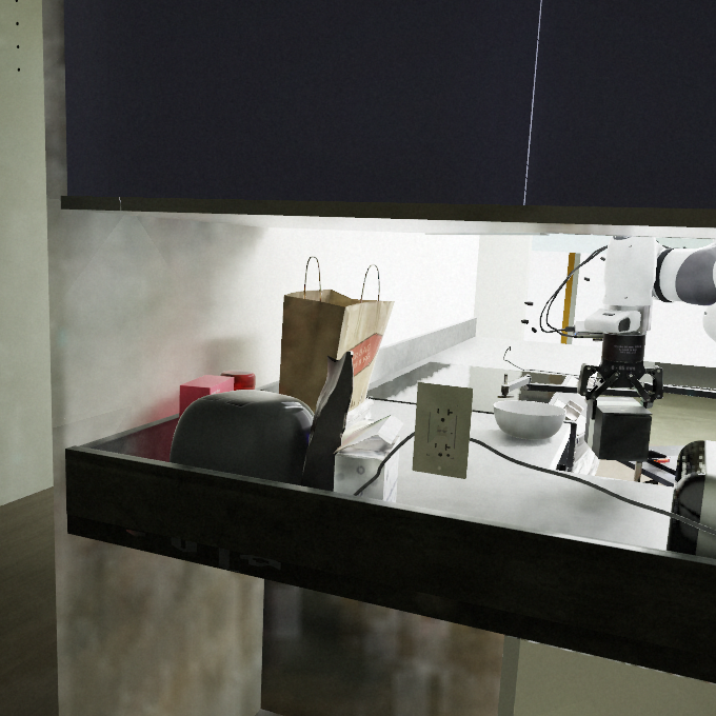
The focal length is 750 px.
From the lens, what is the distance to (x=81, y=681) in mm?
1215

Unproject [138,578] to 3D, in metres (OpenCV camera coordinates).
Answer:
(-0.399, 0.401, 1.338)

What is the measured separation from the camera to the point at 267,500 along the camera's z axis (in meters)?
1.01

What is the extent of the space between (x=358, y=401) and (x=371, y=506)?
74.6 cm

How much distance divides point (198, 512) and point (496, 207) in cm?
58.3

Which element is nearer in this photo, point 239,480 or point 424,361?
point 239,480

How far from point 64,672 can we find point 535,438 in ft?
3.56

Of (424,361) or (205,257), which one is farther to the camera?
(424,361)

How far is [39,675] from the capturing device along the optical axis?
216.5cm

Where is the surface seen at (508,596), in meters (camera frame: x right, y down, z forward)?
(0.182, 0.290, 0.901)

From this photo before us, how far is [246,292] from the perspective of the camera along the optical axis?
5.301ft

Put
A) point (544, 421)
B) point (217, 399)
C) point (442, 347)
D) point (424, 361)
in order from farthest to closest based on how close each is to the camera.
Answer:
point (442, 347) → point (424, 361) → point (544, 421) → point (217, 399)

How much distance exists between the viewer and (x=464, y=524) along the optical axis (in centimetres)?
91.0

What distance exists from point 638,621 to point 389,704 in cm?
106.5

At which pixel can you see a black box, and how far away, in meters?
(629, 418), 1.329 meters

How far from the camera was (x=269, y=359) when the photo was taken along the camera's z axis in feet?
5.72

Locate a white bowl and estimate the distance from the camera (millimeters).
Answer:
(528, 426), 1703 millimeters

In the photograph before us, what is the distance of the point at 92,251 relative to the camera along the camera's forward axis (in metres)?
1.15

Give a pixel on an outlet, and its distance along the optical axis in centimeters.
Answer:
(432, 445), 91.5 centimeters

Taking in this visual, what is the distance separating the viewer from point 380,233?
7.853ft
